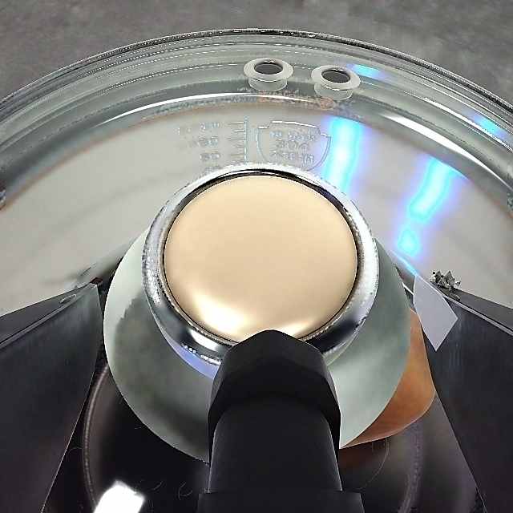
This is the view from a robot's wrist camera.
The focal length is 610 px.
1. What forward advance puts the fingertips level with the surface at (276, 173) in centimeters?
0.6 cm
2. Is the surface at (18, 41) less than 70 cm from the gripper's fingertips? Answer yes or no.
yes
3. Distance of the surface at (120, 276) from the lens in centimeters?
14.3 cm
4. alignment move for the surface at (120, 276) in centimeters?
3.3 cm to the left and 0.1 cm up
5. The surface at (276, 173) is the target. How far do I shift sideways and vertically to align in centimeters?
0.3 cm to the right and 2.7 cm up
